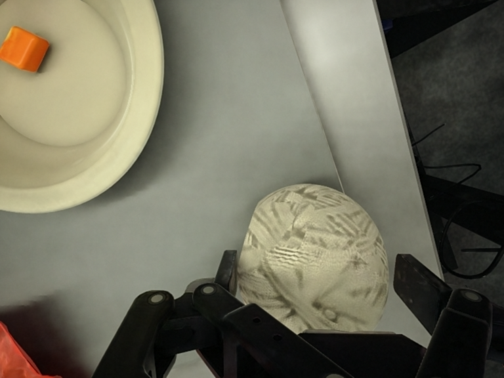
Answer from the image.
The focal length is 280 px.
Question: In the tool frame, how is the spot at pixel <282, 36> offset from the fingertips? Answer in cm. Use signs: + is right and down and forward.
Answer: [-2, -13, 2]

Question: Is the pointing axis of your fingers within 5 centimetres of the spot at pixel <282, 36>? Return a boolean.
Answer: false

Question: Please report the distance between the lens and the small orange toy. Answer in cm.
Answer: 16

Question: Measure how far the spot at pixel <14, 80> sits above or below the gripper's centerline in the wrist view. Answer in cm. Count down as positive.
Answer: -10

